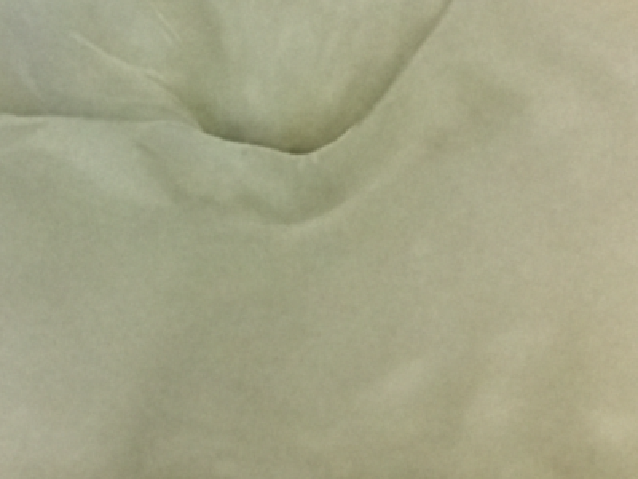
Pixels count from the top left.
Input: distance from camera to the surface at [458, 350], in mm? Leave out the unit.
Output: 63
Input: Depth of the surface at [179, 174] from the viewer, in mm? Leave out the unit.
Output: 84
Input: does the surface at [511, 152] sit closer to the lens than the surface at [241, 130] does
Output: Yes.
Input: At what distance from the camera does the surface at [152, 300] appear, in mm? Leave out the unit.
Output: 69
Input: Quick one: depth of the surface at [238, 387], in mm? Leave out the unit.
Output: 64
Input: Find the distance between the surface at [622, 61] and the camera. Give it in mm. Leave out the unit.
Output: 73
